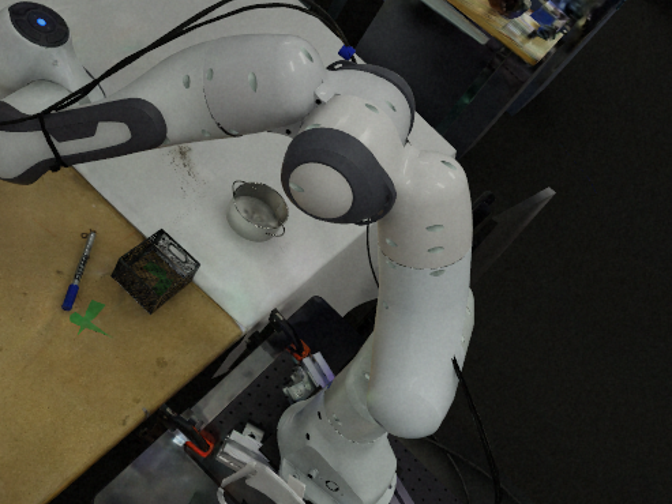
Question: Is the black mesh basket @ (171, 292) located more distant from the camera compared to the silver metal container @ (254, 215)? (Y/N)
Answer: N.

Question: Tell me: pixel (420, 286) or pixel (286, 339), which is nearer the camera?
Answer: Pixel (420, 286).

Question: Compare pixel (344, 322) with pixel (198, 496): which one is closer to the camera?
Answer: Pixel (198, 496).

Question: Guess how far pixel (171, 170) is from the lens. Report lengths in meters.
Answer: 1.49 metres.

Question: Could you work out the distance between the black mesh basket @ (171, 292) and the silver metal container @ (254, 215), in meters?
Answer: 0.31 metres.

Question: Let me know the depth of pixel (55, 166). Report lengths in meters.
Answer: 0.80 metres.

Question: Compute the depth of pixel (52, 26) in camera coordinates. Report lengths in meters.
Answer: 0.86 metres.

